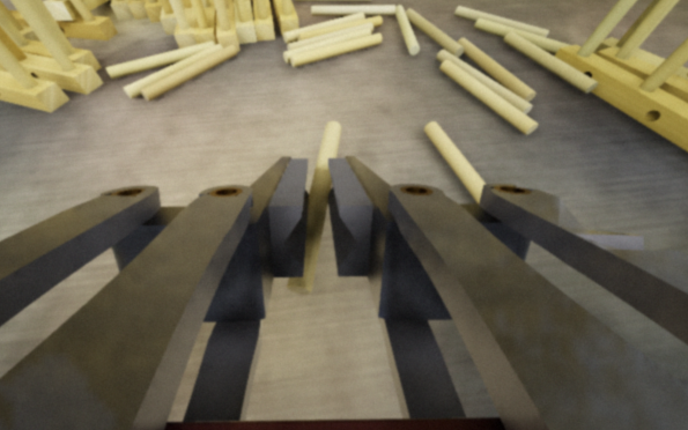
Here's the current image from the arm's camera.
(1) Depth of the wooden dowel located at (490, 65) from the viewer? Give it in cm.
Solution: 23.5 cm
(2) Work out how far the loose dowel located at (169, 57) is from the camera's viewpoint. Give it in cm.
Solution: 21.7 cm
(3) Which is farther out, the point at (14, 139) or the peg rack located at (615, 83)?
Solution: the peg rack located at (615, 83)
(4) Depth of the point at (472, 50) from the viewer? Give it in cm.
Solution: 24.8 cm
